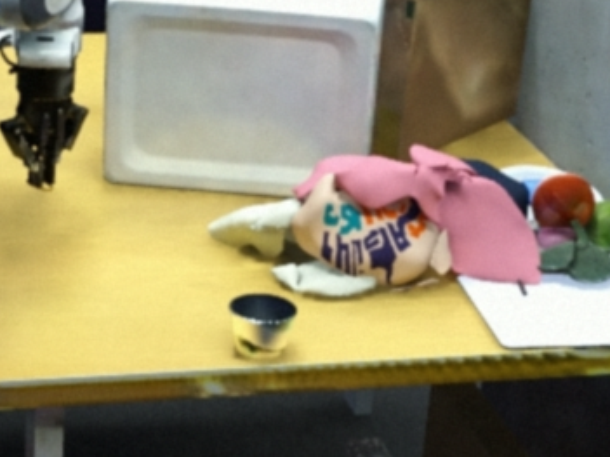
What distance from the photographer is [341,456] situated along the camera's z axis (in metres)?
3.49

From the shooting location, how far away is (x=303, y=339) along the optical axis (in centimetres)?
224.7

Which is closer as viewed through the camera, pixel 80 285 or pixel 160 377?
pixel 160 377

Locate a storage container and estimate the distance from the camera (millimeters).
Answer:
(233, 122), 2612 millimeters

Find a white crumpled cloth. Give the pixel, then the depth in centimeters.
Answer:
[265, 235], 243.4 centimeters

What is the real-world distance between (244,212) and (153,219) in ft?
0.49

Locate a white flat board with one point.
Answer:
[550,325]

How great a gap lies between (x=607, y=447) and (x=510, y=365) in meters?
0.52

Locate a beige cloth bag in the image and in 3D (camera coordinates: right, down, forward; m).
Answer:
(411,238), at (0.131, 0.013, 2.373)

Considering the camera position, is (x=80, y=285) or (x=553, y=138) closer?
(x=80, y=285)

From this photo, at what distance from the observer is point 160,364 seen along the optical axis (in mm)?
2160

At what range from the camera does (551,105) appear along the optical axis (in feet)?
9.40

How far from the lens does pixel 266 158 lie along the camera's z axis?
262.9 cm

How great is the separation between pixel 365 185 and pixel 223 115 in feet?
1.10

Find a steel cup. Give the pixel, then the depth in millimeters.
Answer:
(254, 313), 2233 millimeters

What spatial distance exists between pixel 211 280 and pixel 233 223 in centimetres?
10.6

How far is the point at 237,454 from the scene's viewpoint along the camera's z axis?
3.46 m

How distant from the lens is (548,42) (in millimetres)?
2869

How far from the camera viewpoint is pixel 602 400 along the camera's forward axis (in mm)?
2734

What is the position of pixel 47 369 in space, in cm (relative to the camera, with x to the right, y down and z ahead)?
(-28.8, 15.8, 212.7)

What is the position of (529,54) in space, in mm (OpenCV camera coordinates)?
(342, -266, 2939)
